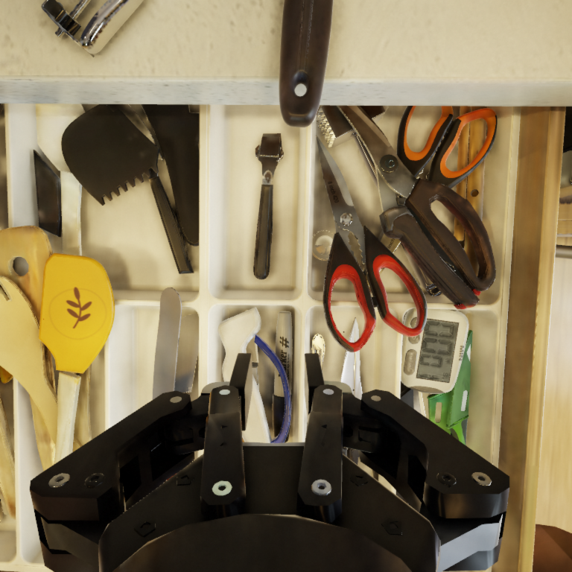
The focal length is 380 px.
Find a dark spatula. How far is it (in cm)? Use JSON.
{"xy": [312, 21], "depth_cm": 22.6}
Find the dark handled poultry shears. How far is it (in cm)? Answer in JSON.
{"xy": [436, 262], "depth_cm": 34.4}
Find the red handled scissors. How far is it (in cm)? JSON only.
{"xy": [373, 260], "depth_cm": 35.8}
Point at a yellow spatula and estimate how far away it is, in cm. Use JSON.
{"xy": [91, 302], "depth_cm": 35.9}
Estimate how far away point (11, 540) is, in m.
0.42
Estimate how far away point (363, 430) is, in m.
0.15
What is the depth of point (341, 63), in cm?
24.4
